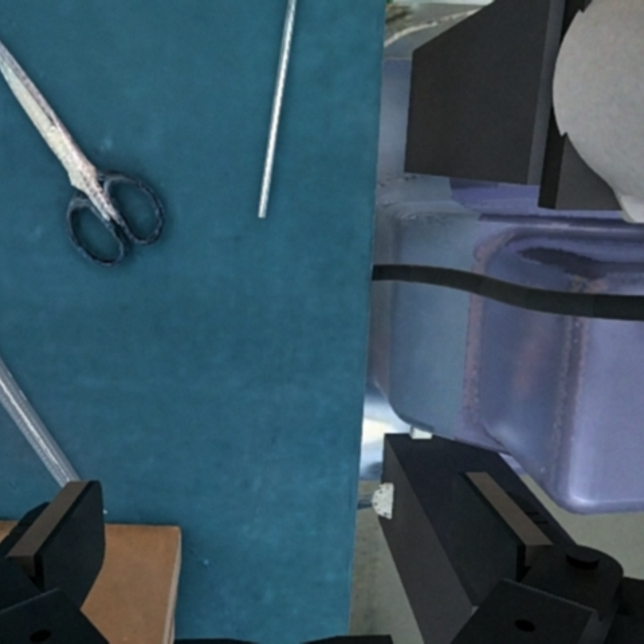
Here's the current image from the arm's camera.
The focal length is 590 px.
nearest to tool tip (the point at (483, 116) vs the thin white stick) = thin white stick
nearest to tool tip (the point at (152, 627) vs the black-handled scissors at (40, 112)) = point at (152, 627)
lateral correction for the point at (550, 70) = right
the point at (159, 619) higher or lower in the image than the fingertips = lower
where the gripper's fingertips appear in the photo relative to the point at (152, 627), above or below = above
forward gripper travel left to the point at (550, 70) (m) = 0.275
